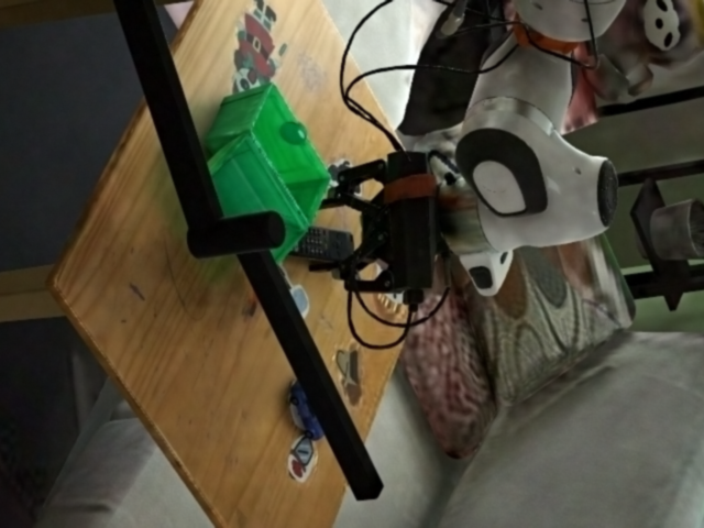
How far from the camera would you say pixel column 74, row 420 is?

approx. 10.3 feet

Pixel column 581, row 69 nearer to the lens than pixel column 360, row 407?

nope

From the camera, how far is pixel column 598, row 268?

approx. 13.1 feet

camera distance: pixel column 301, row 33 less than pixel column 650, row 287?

yep

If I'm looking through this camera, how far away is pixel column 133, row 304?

approx. 7.9 feet

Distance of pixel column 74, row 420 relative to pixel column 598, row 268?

approx. 3.8 feet

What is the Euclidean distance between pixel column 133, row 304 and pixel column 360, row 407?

approx. 1.4 feet

